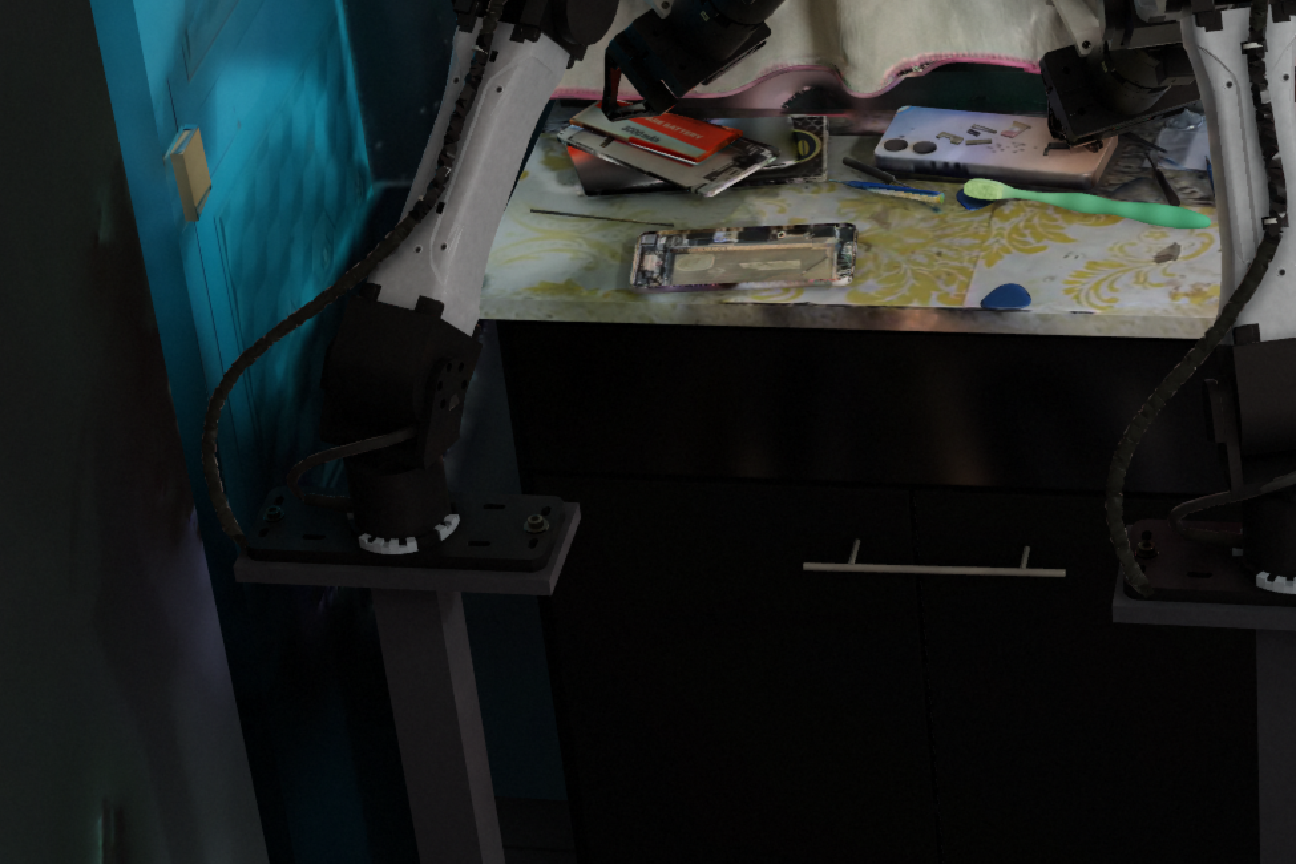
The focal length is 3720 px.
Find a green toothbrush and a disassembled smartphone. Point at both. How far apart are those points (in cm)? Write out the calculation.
Green toothbrush: at (1167, 214), depth ≈ 257.0 cm
Disassembled smartphone: at (816, 257), depth ≈ 260.3 cm
Difference in the image plane ≈ 24.1 cm
Depth difference = 260.3 - 257.0 = 3.3 cm
Distance = √(difference in the image plane² + depth difference²) = √(24.1² + 3.3²) = 24.3 cm
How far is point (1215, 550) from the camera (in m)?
2.243
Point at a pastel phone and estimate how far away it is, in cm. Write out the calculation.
Pixel: (919, 140)
Edge pixels: (882, 136), (1109, 158)
Apparent size = √((1109 - 882)² + (158 - 136)²) = 228 px
True size ≈ 16.8 cm
Depth = focal length · true size / apparent size = 3720 · 16.8 / 228 = 274.1 cm
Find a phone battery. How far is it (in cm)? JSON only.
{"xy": [678, 142], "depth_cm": 274.1}
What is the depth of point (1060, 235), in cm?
258.8
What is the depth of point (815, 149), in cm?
272.4
